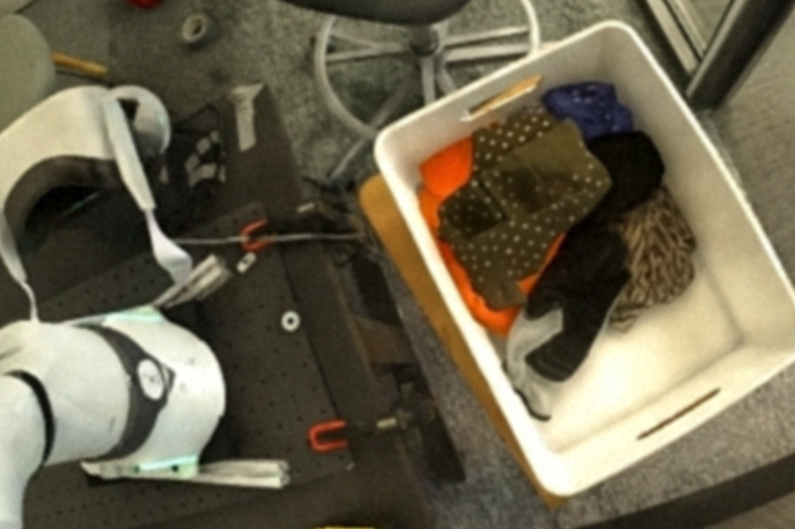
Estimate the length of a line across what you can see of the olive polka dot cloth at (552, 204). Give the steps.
Actual size ~ 17.6 cm
Edges: (460, 267), (604, 169)
Apparent size = sqrt((604 - 460)**2 + (267 - 169)**2) = 174 px
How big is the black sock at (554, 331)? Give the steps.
Actual size ~ 20.2 cm
Edges: (519, 394), (612, 231)
Apparent size = sqrt((612 - 519)**2 + (394 - 231)**2) = 188 px
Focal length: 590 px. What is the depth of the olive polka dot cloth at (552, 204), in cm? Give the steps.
Depth = focal length * actual size / apparent size = 590 * 17.6 / 174 = 59.7 cm
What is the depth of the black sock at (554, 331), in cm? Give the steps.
Depth = focal length * actual size / apparent size = 590 * 20.2 / 188 = 63.4 cm
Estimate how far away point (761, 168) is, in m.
1.34
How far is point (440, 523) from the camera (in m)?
1.20
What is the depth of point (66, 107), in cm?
45.5
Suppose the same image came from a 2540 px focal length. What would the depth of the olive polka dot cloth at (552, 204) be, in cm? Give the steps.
Depth = focal length * actual size / apparent size = 2540 * 17.6 / 174 = 256.9 cm
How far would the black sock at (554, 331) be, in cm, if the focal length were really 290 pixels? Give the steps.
Depth = focal length * actual size / apparent size = 290 * 20.2 / 188 = 31.2 cm
